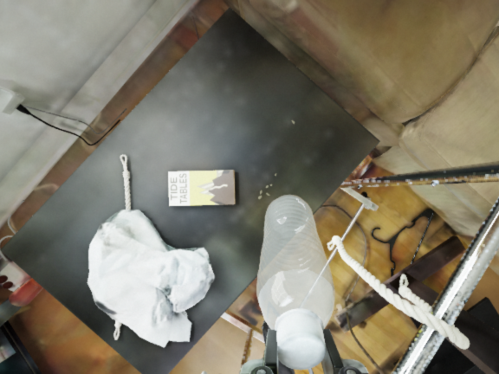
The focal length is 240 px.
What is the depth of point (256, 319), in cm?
109.9
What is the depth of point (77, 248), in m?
0.64
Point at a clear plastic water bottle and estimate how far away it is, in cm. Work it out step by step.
Pixel: (283, 259)
Edges: (259, 262), (327, 261)
Apparent span = √((327 - 259)² + (262 - 261)²) = 68 px
Real span ≈ 5.6 cm
Depth = focal length × real span / apparent span = 240 × 5.6 / 68 = 19.8 cm
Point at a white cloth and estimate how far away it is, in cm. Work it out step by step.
Pixel: (135, 285)
Edges: (90, 245), (194, 304)
Apparent span = √((194 - 90)² + (304 - 245)²) = 120 px
Real span ≈ 29.2 cm
Depth = focal length × real span / apparent span = 240 × 29.2 / 120 = 58.4 cm
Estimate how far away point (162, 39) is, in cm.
110.7
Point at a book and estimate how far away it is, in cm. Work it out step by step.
Pixel: (182, 191)
Edges: (169, 188), (234, 187)
Apparent span = √((234 - 169)² + (188 - 187)²) = 65 px
Real span ≈ 17.2 cm
Depth = focal length × real span / apparent span = 240 × 17.2 / 65 = 63.5 cm
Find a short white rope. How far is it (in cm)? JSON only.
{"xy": [125, 175], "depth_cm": 63.4}
